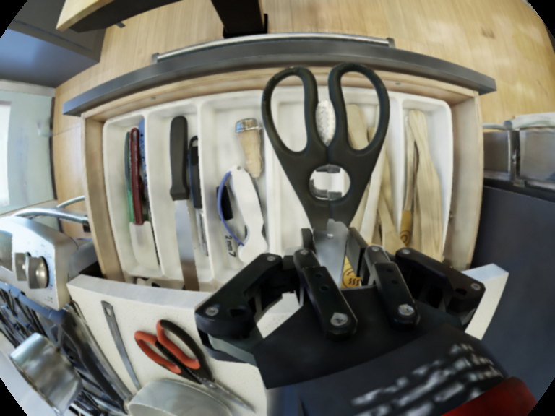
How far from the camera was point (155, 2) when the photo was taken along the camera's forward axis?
0.214m

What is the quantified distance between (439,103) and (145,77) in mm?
407

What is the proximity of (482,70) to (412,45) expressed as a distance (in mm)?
623

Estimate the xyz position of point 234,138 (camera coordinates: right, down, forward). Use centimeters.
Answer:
(-6.5, -10.6, 32.4)

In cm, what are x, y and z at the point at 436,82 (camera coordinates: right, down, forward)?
(21.3, -16.8, 21.4)

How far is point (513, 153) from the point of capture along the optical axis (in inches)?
7.94

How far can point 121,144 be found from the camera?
326mm

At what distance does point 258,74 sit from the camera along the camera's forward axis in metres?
0.229

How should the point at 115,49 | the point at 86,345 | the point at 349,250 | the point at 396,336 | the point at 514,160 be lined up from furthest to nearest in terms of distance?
the point at 115,49 → the point at 86,345 → the point at 514,160 → the point at 349,250 → the point at 396,336

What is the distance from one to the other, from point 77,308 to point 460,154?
2.199 ft

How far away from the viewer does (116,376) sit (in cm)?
26.2

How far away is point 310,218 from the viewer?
0.156m

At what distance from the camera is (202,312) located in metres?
0.076

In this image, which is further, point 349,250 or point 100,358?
point 100,358

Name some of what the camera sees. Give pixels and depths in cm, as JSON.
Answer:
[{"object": "black handled utensil", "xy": [181, 144], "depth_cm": 30.7}, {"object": "steel ladle", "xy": [121, 348], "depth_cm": 23.8}, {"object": "red handled shears", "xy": [176, 355], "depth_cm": 21.4}, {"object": "black scissors", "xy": [343, 210], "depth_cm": 14.7}]

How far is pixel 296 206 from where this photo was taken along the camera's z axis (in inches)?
13.43

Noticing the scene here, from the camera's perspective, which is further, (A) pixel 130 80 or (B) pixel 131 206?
(B) pixel 131 206

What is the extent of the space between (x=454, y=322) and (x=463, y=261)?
317 mm
